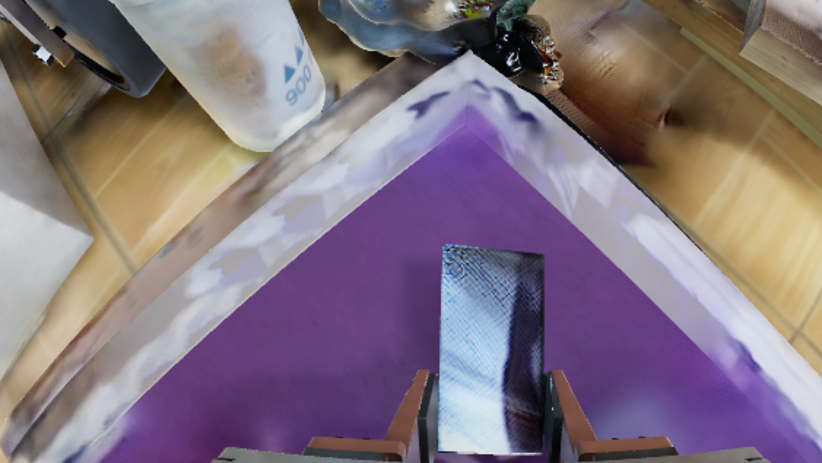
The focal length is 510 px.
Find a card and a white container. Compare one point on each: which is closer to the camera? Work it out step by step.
Card: at (504, 416), depth ≈ 19.2 cm
White container: at (229, 19), depth ≈ 22.5 cm
Comparison: 19.2 < 22.5
Closer: card
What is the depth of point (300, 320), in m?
0.285
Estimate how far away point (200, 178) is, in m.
0.356
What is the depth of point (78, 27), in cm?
22.1
